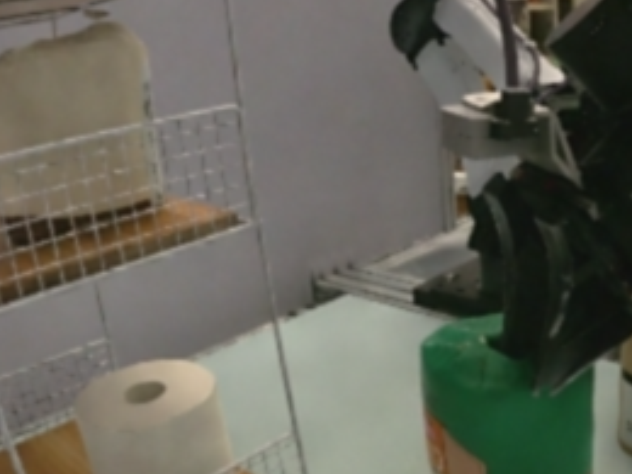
- Okay, how far behind the surface at (553,183) does the surface at (412,309) sit, in centimetres? Leave out the unit.
= 55.4
- The green paper roll near (501,429) is how far from the camera, in centimetres? Leave out the unit.
= 41.0
- Give the 3D distance separating the surface at (567,266) and the green paper roll near (501,429). I need it in centimetres. Leave out the unit.
= 11.5
